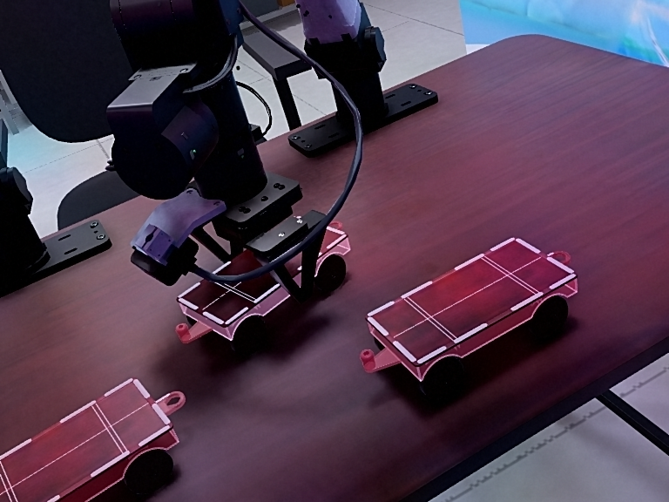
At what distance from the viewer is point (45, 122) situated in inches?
64.03

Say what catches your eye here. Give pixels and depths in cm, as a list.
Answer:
- red toy carriage [491, 302]: 57.1 cm

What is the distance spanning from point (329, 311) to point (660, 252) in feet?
0.951

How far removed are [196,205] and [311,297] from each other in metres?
0.154

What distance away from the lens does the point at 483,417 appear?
21.25 inches

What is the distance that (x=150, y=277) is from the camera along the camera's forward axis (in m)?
0.799

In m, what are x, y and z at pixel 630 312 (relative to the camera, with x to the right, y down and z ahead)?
(0.232, 0.048, 0.594)

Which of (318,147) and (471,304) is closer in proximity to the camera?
(471,304)

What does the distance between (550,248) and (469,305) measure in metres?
0.150

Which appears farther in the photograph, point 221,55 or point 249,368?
point 249,368

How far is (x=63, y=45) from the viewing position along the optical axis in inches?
62.56

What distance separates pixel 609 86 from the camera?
926mm

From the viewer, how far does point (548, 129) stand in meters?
0.871

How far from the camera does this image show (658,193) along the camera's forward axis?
2.356 ft

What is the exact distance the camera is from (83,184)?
1.700 m

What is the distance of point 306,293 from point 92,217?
0.412 m

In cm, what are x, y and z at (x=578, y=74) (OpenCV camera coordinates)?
(31.5, -22.7, 97.5)

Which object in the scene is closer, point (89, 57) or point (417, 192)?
point (417, 192)
